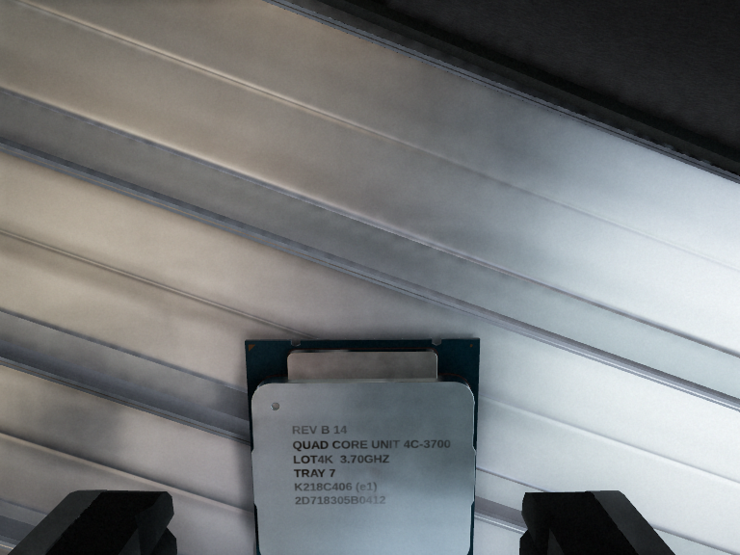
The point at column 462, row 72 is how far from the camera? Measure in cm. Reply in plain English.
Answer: The depth is 8.2 cm.
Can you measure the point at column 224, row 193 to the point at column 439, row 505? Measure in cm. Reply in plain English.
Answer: Just about 7.4 cm.
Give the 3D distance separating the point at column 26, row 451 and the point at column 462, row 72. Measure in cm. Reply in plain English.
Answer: Best guess: 11.3 cm.
